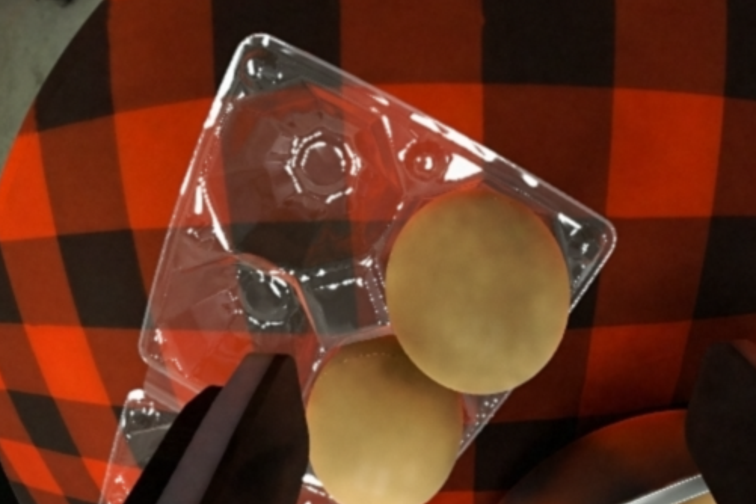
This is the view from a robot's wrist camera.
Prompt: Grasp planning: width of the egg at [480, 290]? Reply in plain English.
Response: Maybe 40 mm.

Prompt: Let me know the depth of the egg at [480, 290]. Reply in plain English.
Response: It's roughly 87 mm from the lens.

